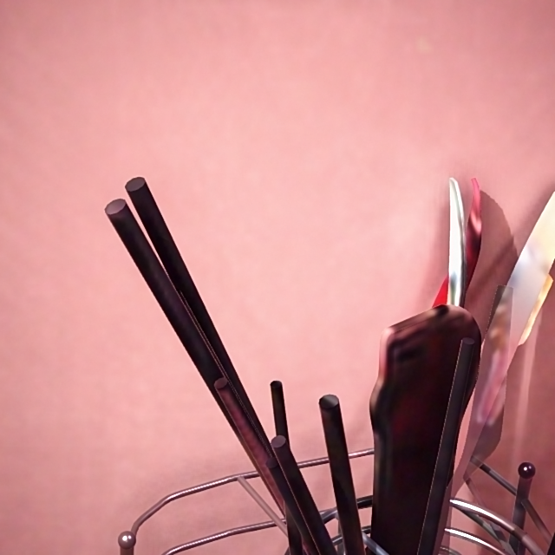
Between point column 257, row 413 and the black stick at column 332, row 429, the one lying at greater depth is point column 257, row 413.
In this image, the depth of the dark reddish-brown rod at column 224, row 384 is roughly 46 cm.
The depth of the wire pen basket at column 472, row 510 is 55 cm.
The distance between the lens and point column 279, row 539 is 64 cm.
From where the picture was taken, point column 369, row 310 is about 59 cm away.
